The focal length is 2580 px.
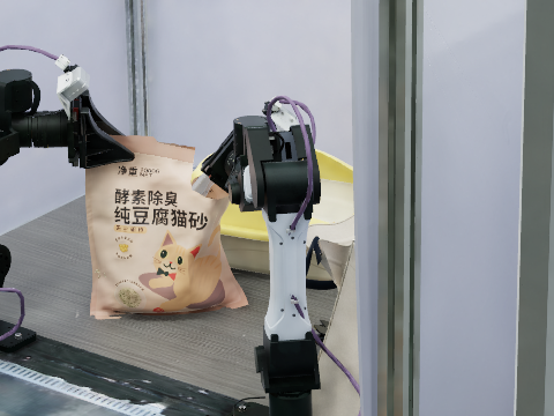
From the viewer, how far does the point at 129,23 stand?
4729 millimetres

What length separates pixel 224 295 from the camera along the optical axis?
417.2 centimetres

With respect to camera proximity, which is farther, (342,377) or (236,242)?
(236,242)

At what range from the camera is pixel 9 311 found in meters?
4.175

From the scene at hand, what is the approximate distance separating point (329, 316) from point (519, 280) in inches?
42.31

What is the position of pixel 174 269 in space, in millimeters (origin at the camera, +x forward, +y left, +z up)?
(4106, 162, -98)

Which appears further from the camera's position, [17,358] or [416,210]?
[17,358]

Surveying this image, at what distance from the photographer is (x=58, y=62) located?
158.03 inches

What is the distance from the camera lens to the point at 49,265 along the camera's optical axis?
4.345m

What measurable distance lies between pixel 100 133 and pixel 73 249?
1.384 ft

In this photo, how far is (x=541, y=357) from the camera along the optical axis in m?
3.110

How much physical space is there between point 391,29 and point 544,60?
0.213 meters

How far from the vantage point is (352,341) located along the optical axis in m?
3.730

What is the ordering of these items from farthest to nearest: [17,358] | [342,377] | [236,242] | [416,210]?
1. [236,242]
2. [17,358]
3. [342,377]
4. [416,210]

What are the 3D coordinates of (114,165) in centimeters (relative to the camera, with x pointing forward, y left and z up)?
(409.5, 25.7, 6.7)

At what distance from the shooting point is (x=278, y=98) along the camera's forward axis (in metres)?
3.633

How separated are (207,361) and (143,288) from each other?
187 mm
